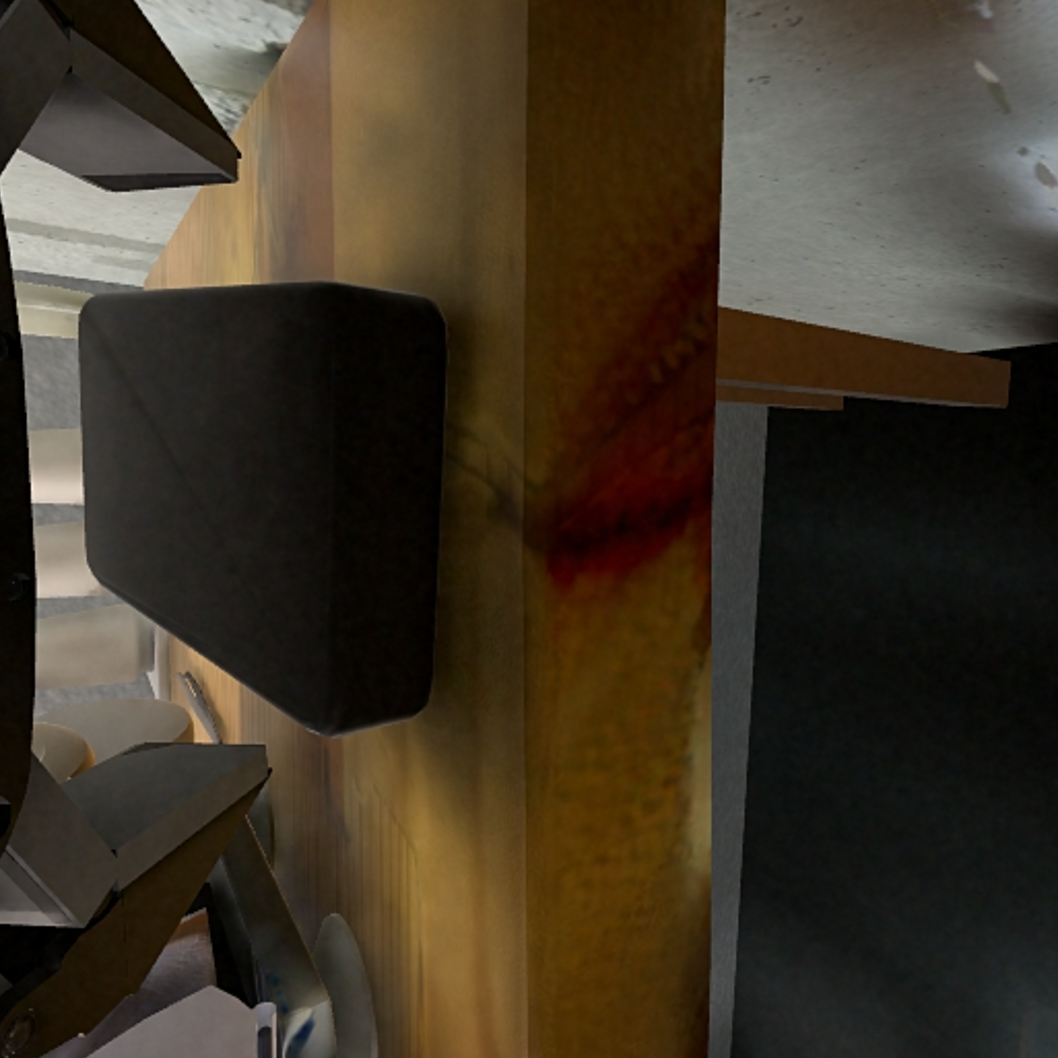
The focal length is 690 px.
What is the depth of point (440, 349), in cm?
12.1
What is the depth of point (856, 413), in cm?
93.8
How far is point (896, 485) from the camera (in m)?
0.897
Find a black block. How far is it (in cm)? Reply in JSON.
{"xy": [246, 487], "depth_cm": 13.5}
